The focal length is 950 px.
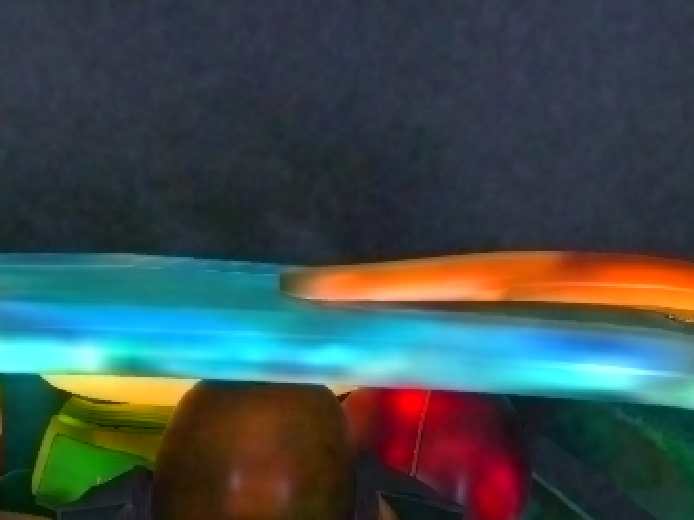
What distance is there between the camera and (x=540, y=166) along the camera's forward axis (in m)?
0.263

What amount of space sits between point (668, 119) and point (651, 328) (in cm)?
13.3

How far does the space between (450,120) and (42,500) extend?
0.476ft

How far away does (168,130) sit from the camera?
0.252 meters

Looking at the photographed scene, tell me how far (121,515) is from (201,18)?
13.1 cm

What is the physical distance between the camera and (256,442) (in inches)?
7.27

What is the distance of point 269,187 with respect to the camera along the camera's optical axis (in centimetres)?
25.8

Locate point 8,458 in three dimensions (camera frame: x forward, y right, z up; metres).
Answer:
(0.265, -0.098, -0.057)

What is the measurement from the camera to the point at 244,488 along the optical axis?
183 mm

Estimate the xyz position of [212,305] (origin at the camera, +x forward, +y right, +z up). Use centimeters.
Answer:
(13.3, -1.9, -0.7)

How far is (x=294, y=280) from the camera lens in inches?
5.51

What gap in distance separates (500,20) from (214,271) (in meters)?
0.132

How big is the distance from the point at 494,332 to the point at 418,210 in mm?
130

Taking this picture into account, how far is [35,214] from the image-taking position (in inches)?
9.99

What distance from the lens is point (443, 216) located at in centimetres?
26.4

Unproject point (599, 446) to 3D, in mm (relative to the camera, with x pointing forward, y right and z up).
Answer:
(216, 56, -42)

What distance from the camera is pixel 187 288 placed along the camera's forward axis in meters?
0.142
